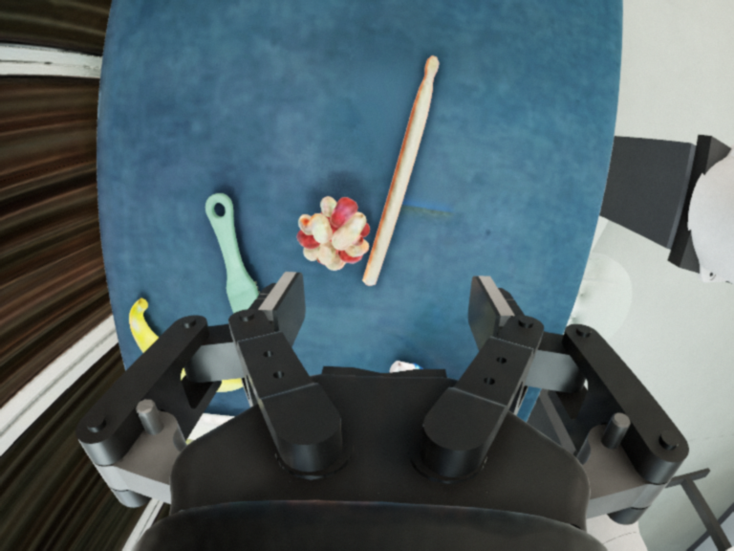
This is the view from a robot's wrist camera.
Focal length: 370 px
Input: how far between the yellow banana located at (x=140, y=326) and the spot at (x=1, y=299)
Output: 0.271 meters
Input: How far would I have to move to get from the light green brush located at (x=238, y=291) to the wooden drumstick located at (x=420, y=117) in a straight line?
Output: 0.260 meters
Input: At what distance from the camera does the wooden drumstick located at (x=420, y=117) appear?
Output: 0.315 meters
